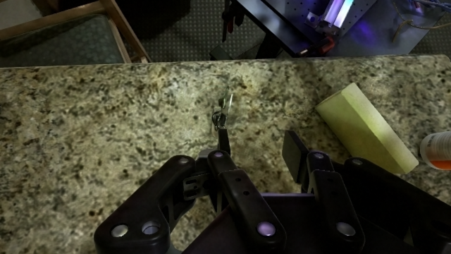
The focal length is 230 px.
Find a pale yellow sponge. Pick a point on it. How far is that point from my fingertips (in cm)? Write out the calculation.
Where the fingertips would meet: pixel (254, 140), depth ~ 17.4 cm
Pale yellow sponge: pixel (361, 137), depth ~ 27.9 cm
Ahead = object depth - fingertip depth = 27.9 - 17.4 = 10.5 cm
Right of the fingertips ~ 14.2 cm
Down from the fingertips ~ 0.3 cm
Total distance = sqrt(ahead**2 + right**2 + down**2) = sqrt(10.5**2 + 14.2**2 + 0.3**2) = 17.7 cm
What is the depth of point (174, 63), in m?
0.331
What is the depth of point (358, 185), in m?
0.120
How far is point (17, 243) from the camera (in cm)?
28.1
